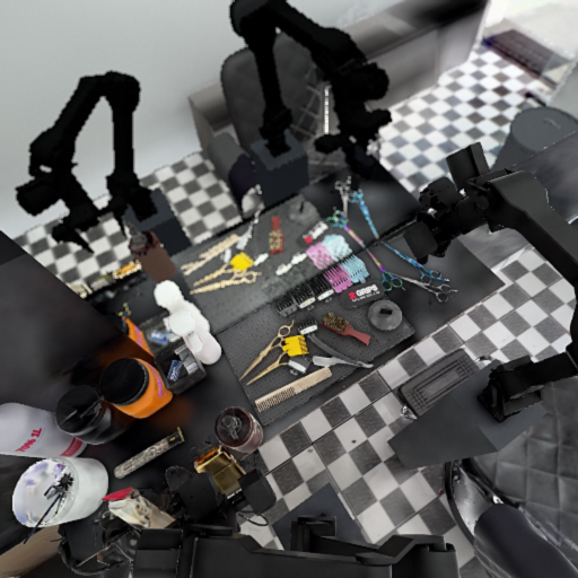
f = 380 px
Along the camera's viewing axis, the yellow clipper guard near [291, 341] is 89.2 cm out.
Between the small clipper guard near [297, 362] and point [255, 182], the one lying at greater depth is the small clipper guard near [297, 362].
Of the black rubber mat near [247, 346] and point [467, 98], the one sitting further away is the black rubber mat near [247, 346].
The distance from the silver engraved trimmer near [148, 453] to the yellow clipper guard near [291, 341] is 38.9 cm.
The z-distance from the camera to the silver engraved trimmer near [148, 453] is 80.4 cm.
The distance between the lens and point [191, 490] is 57.9 cm.
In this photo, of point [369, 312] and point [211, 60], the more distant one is point [369, 312].
